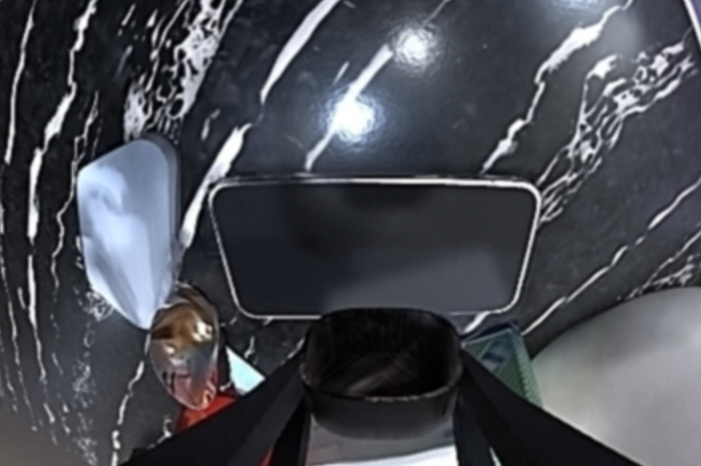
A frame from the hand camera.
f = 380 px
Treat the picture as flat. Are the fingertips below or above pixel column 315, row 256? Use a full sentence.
The fingertips appear below pixel column 315, row 256 in the picture.
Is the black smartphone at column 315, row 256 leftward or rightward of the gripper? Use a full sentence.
Horizontally, the black smartphone is offset from the gripper to the left.
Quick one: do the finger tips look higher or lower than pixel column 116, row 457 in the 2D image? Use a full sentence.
The finger tips are higher in the 2D image.
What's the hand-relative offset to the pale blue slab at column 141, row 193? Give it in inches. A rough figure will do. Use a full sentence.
The move that takes the tool tip to the pale blue slab, in its own frame, is 4 inches to the left, 2 inches up and 2 inches forward.
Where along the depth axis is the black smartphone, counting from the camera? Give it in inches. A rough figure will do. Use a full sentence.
The distance from the camera to the black smartphone is 7 inches.
